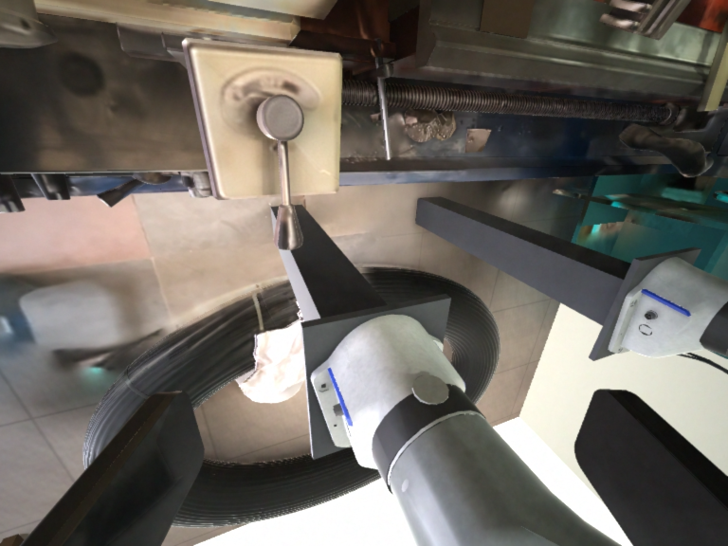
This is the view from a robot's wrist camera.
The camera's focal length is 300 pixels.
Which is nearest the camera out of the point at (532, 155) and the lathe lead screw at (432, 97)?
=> The lathe lead screw at (432, 97).
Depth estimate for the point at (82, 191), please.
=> Roughly 0.449 m.
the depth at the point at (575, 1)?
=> Roughly 0.355 m.
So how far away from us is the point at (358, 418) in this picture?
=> Roughly 0.299 m.
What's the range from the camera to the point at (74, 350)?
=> Roughly 1.049 m.
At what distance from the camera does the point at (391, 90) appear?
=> Roughly 0.419 m.
